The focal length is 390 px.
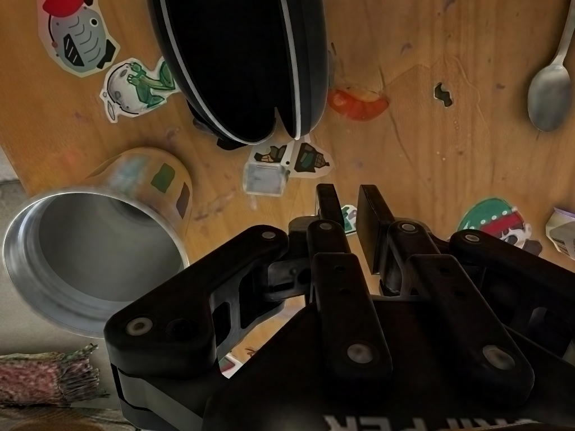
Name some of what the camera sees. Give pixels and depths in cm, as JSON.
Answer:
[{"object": "silver spoon", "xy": [549, 111], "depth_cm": 30.6}]

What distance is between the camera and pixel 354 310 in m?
0.08

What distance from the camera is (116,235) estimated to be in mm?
301

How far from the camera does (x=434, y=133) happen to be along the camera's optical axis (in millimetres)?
317

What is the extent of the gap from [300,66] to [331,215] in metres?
0.11

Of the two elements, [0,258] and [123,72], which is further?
[123,72]

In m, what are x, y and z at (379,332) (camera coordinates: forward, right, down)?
(0.077, 0.018, 0.023)

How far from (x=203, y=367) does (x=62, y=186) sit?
0.957ft

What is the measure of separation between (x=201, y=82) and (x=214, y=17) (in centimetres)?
4.3

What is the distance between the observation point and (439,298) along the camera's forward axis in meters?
0.09

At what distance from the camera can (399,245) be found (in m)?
0.12

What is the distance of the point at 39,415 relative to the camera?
1075 mm

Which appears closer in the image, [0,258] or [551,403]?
[551,403]

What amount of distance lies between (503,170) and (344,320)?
0.32 meters

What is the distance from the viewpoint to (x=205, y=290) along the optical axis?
3.71 inches

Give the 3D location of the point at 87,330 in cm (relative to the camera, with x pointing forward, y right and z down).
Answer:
(23.2, -11.8, 6.8)

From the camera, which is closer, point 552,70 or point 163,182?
point 163,182

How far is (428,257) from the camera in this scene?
0.10m
